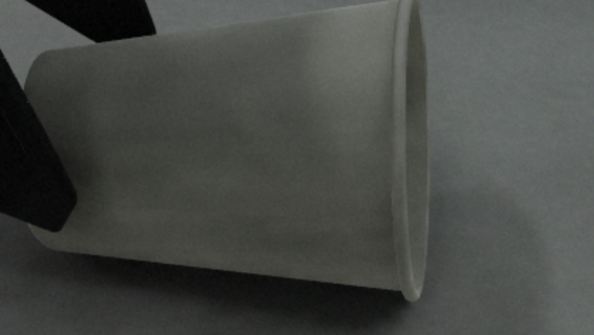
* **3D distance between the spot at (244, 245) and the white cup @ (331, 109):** 4.2 cm
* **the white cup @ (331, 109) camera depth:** 28.6 cm
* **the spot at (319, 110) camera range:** 28.7 cm
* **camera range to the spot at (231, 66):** 29.8 cm
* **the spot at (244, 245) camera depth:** 30.2 cm
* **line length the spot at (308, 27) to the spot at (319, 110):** 2.6 cm
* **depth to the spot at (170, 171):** 29.7 cm
